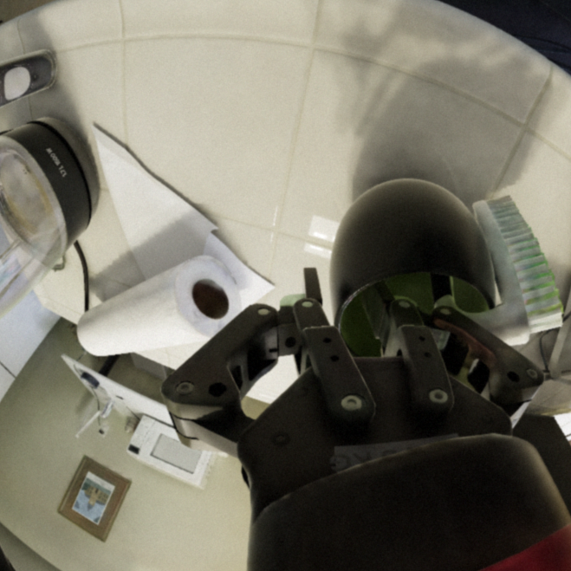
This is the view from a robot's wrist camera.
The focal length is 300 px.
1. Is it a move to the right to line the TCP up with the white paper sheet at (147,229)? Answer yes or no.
no
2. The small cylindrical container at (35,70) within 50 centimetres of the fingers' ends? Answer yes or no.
yes
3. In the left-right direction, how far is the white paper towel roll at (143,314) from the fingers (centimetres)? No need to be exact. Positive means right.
-17
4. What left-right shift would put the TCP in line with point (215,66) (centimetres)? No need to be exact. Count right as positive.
-8
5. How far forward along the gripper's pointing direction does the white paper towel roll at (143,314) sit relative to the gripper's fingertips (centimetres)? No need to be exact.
8
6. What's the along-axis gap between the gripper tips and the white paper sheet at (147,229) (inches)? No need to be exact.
5
